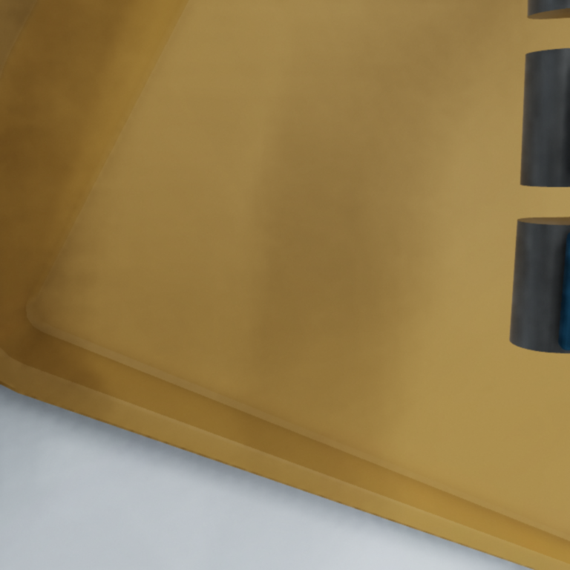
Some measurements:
Depth reading at the point at (555, 556) (mm)?
Answer:
316
Depth reading at the point at (368, 348) (mm)?
Answer:
257
Depth reading at the point at (34, 16) (mm)?
Answer:
159
Depth reading at the point at (335, 156) (mm)?
Answer:
236
Depth reading at the point at (236, 372) (mm)?
Answer:
232
Depth reading at the point at (57, 393) (mm)?
Answer:
192
How far into the scene is the point at (389, 273), counting from the camera (mm)?
Answer:
255
How far does the point at (57, 393) sit from the point at (34, 16) (mm)?
Answer:
98
